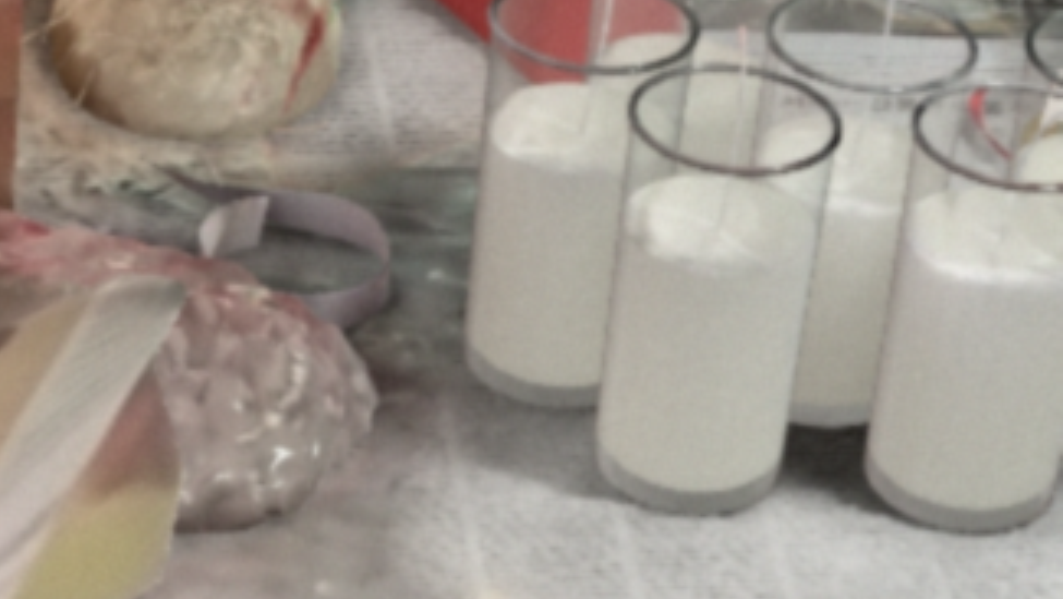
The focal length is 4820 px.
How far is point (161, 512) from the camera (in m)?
1.716
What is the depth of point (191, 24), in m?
2.072
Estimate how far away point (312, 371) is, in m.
1.848
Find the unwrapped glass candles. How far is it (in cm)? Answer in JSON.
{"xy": [698, 201], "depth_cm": 176.1}
